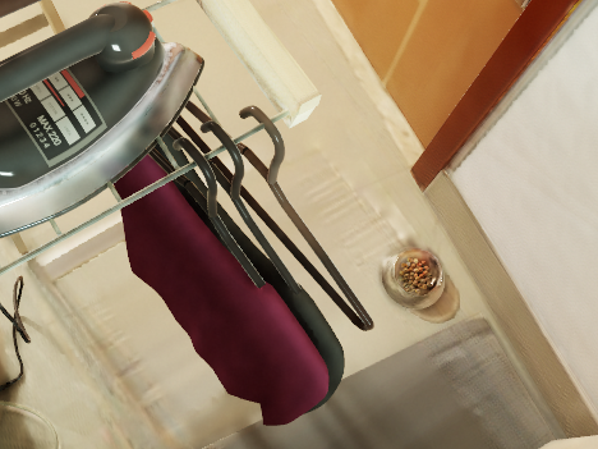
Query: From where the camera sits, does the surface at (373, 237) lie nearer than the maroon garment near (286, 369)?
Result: No.
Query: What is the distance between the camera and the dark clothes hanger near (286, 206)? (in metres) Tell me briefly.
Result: Roughly 0.67 meters.
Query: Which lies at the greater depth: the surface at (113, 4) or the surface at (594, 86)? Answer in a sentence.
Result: The surface at (594, 86) lies farther out.
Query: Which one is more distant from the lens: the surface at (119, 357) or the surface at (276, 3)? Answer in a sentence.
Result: The surface at (276, 3) is the more distant one.
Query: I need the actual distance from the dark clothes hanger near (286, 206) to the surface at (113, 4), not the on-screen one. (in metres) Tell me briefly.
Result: Straight line: 0.26 meters.
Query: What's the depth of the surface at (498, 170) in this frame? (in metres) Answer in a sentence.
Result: It's roughly 1.32 meters from the lens.
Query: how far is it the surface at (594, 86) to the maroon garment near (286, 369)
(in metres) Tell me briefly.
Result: Around 0.65 meters.
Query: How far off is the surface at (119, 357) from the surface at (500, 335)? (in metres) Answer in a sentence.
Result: The distance is about 0.84 meters.
